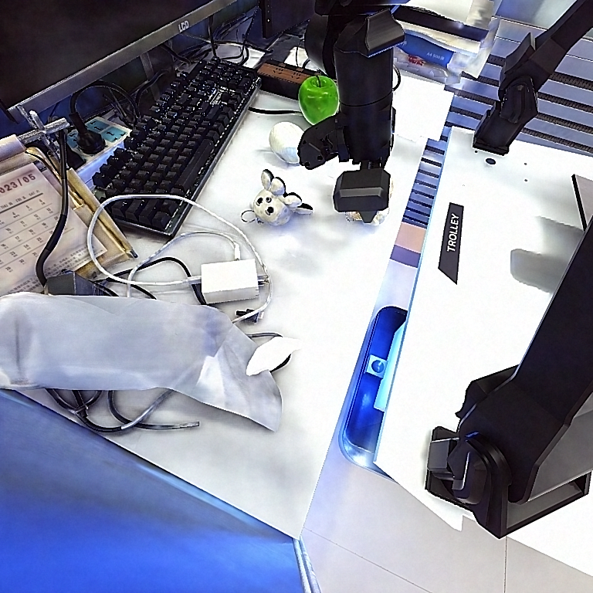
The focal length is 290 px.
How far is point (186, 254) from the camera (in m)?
0.409
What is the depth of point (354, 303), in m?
0.387
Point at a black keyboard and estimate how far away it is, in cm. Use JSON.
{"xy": [166, 160], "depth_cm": 44.5}
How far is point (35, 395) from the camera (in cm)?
30.6
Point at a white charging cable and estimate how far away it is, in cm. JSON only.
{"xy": [196, 279], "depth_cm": 36.6}
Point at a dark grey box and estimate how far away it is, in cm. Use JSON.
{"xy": [66, 279], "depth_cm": 31.6}
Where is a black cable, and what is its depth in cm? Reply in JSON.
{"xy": [61, 223], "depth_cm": 29.3}
